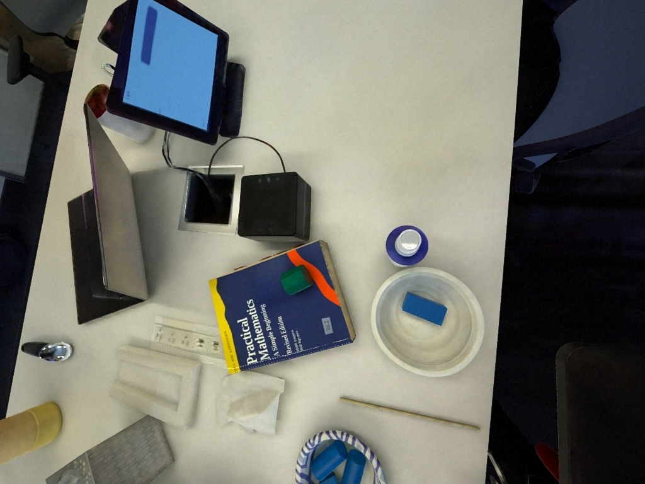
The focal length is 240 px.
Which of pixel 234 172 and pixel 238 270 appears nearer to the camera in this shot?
pixel 238 270

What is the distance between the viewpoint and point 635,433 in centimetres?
22.2

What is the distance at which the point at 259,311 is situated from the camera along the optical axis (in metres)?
0.444

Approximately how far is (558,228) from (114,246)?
4.773 feet

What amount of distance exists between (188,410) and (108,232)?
37.9 cm

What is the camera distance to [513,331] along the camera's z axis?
0.992 meters

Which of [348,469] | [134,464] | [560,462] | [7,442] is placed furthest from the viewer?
[7,442]

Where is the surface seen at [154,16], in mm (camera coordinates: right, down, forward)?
(-318, -426, 455)

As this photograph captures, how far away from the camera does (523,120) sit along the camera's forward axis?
764 mm

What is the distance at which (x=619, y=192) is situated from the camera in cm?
95.3

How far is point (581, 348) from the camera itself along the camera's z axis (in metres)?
0.240

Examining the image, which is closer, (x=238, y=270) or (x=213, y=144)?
(x=238, y=270)

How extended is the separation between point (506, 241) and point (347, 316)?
97.5 centimetres

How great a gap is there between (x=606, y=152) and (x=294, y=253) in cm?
137.5

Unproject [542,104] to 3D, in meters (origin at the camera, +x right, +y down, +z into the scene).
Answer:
(0.966, -0.603, 1.062)

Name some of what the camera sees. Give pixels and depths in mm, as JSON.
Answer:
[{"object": "blue textbook", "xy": [277, 314], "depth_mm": 434}, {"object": "black box", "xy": [273, 209], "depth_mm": 435}, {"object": "white rectangular tray", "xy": [148, 392], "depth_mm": 532}, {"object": "laptop", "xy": [121, 266], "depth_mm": 439}, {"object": "white bowl", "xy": [455, 348], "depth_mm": 365}, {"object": "black tablet", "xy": [173, 92], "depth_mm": 466}]

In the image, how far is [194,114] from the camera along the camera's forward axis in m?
0.484

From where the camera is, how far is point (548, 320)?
965 millimetres
